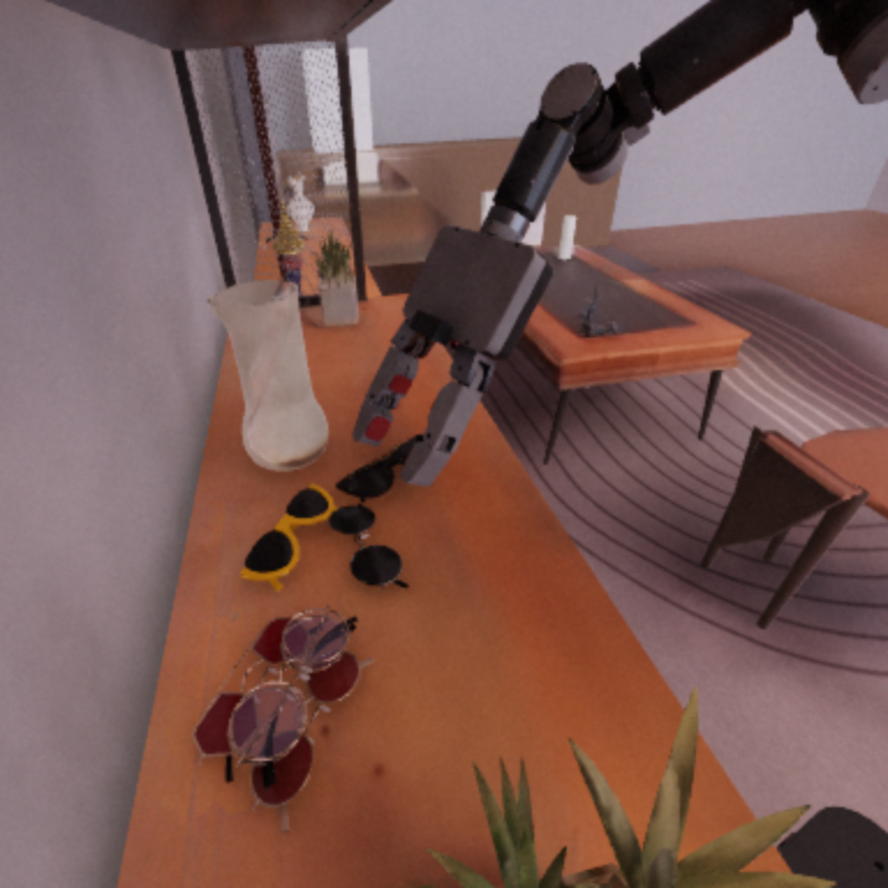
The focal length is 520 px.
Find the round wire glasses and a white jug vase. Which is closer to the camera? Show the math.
Round wire glasses: pixel (257, 736), depth ≈ 33.2 cm
White jug vase: pixel (271, 371), depth ≈ 55.8 cm
Compare the depths: 33.2 < 55.8
Closer: round wire glasses
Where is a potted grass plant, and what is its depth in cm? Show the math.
Pixel: (338, 306)
Endpoints: (329, 233), (342, 325)
Size in the image = √((342 - 329)² + (325 - 233)²) = 93 px
Physical size ≈ 16.8 cm
Distance = focal length × physical size / size in the image = 520 × 16.8 / 93 = 93.9 cm
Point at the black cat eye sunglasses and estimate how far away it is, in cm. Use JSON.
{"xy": [380, 472], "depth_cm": 60.2}
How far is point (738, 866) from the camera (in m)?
0.20
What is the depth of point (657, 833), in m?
0.21
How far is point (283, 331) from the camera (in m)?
0.54
